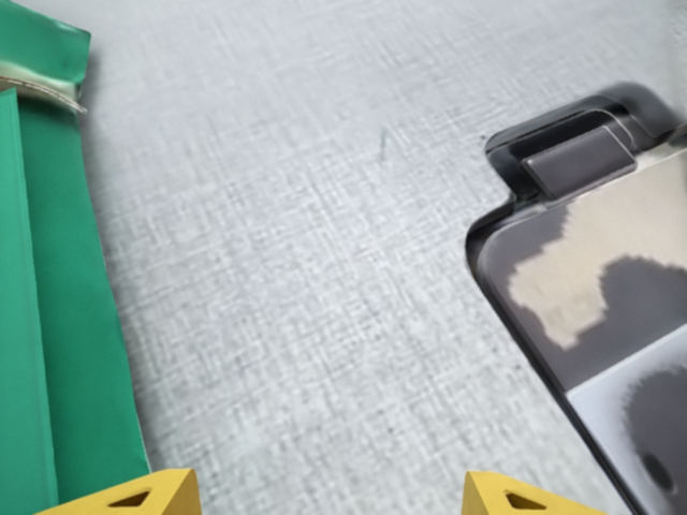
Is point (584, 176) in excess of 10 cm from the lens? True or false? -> true
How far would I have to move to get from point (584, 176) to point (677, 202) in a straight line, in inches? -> Just about 1.4 in.
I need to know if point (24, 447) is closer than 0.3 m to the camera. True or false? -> true
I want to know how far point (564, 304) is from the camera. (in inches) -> Around 7.7 in.
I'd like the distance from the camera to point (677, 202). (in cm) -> 21.5 cm or so.
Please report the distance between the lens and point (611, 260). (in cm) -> 20.3 cm from the camera.
